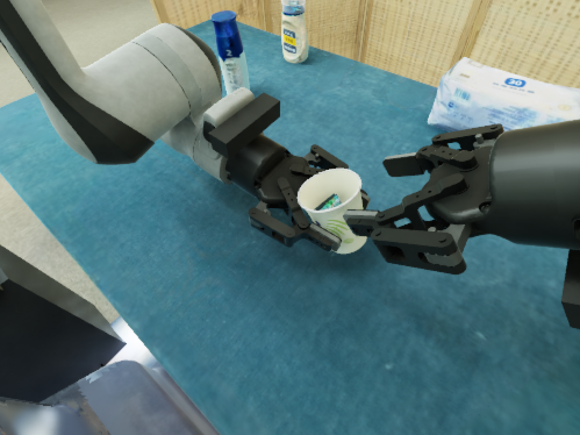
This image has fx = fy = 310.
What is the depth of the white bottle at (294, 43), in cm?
70.8
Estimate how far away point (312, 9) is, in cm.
131.8
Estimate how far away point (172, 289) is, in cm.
38.9
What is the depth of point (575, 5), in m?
0.892
